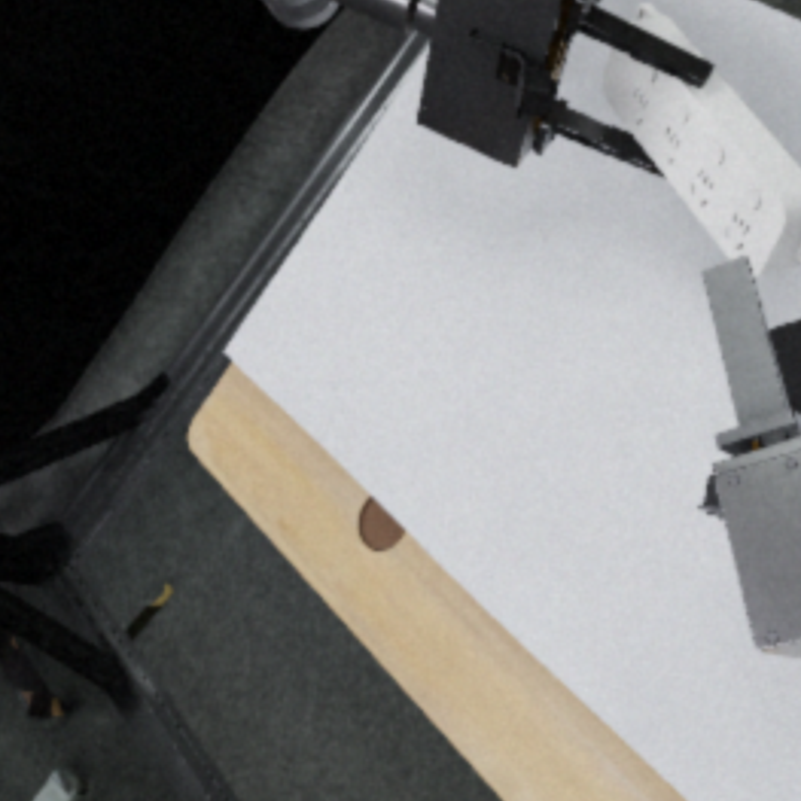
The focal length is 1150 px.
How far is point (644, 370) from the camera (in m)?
0.858
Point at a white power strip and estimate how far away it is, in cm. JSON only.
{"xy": [769, 193], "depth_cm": 69.2}
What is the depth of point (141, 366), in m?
2.109
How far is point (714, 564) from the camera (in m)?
0.790
